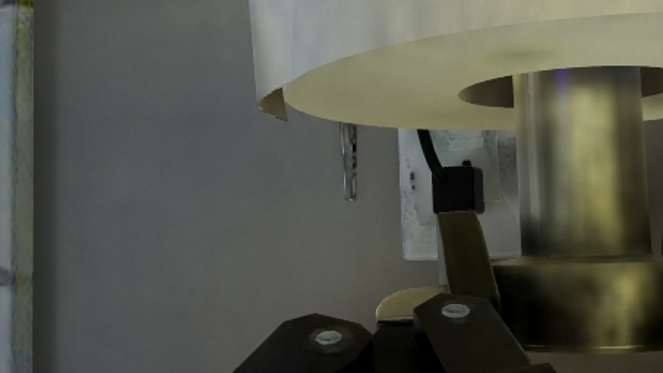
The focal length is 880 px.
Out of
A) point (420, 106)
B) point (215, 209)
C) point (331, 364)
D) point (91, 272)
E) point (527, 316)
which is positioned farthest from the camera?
point (91, 272)

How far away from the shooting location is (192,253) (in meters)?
0.525

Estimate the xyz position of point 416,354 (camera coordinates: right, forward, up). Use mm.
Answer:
(12, 127, -24)

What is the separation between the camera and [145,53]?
548mm

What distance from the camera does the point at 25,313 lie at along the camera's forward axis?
0.566 metres

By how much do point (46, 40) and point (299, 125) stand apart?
20.1 cm

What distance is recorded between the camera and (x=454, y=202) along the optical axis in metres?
0.430

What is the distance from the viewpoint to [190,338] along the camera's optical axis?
52.2 centimetres

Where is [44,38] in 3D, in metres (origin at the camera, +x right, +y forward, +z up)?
(-0.191, 0.584, 0.098)

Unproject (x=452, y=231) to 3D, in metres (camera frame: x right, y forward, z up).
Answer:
(0.022, 0.157, -0.008)

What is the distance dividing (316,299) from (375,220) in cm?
5.6

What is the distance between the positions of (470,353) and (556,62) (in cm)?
4.7

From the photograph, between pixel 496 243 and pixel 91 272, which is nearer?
pixel 496 243

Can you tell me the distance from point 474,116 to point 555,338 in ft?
0.198

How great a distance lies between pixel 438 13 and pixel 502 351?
1.75 inches

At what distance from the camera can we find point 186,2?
537 mm

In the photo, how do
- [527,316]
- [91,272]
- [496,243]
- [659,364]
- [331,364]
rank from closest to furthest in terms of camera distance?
1. [331,364]
2. [527,316]
3. [659,364]
4. [496,243]
5. [91,272]

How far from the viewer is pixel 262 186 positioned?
507 mm

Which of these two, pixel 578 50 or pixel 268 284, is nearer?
pixel 578 50

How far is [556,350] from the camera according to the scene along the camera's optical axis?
13.7 cm

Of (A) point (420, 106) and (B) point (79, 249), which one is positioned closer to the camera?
(A) point (420, 106)

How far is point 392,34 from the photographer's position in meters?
0.117

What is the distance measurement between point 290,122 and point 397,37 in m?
0.387
